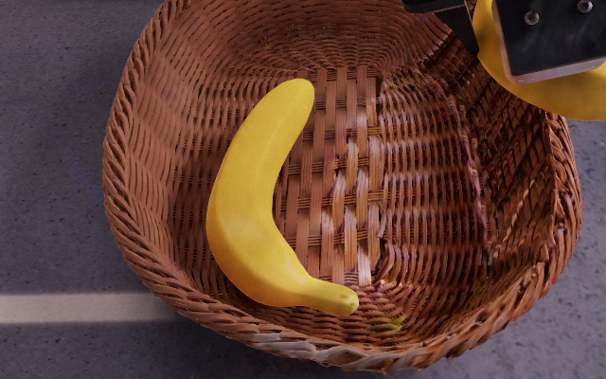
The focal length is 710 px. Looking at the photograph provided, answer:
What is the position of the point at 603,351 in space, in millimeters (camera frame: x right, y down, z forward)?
(180, 97, 424)

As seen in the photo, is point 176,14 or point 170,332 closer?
point 170,332

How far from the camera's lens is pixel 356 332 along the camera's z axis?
42.0cm

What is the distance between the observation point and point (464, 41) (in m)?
0.39

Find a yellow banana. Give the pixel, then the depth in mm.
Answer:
(260, 251), 407 mm

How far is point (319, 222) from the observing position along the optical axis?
475mm

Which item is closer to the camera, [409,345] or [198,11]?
[409,345]

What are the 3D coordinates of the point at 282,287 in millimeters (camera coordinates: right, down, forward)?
(-12, 56, 402)

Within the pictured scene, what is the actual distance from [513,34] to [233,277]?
21.5 cm

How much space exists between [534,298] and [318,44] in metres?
0.31

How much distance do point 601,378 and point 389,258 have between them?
0.463ft

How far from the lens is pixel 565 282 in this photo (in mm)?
454

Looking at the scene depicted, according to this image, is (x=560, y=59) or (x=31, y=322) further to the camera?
(x=31, y=322)

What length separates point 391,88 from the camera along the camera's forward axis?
1.837ft

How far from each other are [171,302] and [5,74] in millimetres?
311

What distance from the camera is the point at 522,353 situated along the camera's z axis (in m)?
0.42

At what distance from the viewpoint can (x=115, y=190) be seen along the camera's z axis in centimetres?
40.2

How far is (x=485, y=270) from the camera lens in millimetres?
444
